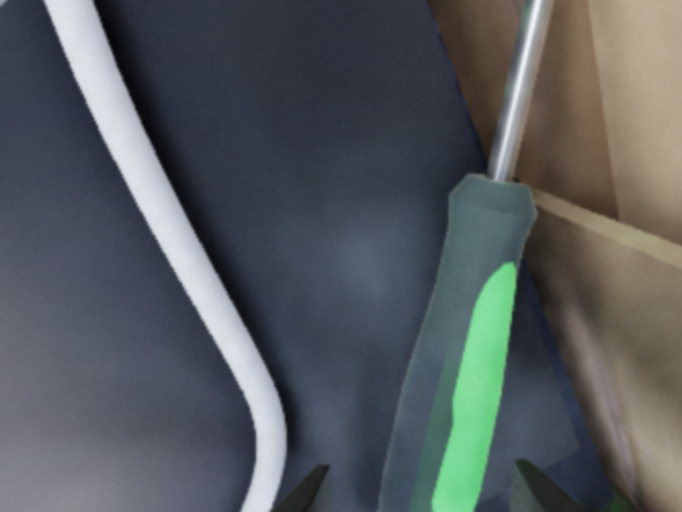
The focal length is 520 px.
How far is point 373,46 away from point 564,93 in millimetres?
51

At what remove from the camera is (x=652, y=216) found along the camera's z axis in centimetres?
10.2

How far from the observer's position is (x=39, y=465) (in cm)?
11.1

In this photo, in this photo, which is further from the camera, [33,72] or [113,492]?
[113,492]

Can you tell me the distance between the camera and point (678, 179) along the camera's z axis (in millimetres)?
91

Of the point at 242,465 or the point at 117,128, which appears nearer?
the point at 117,128

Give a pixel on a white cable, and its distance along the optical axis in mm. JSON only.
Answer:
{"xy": [113, 119], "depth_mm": 86}

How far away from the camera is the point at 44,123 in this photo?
0.091 metres

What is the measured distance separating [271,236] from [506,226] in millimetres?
44

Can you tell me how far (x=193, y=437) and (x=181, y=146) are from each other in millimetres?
59

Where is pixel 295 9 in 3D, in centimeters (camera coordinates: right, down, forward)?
(-0.7, -4.1, 9.0)

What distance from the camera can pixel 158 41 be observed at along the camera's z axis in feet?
0.294

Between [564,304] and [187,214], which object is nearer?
[187,214]

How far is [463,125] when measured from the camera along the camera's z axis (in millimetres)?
101

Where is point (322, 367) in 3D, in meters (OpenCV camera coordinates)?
(-0.003, 0.024, 0.114)

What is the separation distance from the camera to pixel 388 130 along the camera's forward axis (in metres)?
0.099

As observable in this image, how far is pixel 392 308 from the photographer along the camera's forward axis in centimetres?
11.2

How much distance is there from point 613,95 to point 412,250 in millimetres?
52
